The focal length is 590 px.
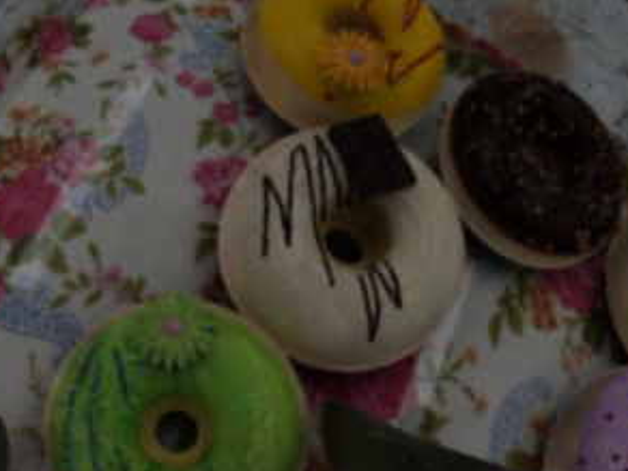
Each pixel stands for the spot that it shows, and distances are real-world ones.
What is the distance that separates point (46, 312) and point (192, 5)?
0.124 m

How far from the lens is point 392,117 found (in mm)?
180

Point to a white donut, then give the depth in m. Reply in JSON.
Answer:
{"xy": [426, 261], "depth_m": 0.157}

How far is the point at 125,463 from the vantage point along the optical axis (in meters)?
0.127

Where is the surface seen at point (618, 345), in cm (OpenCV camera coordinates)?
(11.4, 3.5, 19.8)

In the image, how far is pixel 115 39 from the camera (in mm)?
197

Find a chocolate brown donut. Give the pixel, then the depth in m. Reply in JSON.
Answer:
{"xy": [540, 123], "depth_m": 0.189}

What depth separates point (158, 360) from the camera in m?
0.132

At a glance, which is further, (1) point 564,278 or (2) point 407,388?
(1) point 564,278

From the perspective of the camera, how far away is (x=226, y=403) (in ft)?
0.448

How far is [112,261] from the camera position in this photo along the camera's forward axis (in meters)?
0.170

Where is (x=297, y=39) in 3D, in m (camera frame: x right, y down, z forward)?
(-0.003, -0.059, 0.174)

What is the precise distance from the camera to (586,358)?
19.3cm

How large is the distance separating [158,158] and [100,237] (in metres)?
0.032

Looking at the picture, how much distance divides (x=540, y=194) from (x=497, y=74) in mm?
44

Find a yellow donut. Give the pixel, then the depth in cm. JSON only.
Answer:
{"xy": [304, 41], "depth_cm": 17.4}

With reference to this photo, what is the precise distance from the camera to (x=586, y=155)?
18.6 centimetres

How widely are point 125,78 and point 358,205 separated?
0.092 m
